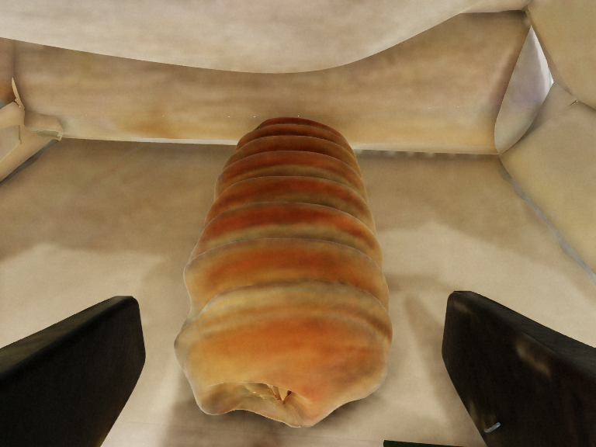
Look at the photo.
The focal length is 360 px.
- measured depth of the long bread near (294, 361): 8.3 cm
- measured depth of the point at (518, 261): 16.3 cm
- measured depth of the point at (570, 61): 16.8 cm
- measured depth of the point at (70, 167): 22.9 cm
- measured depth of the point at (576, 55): 16.1 cm
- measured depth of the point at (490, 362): 7.9 cm
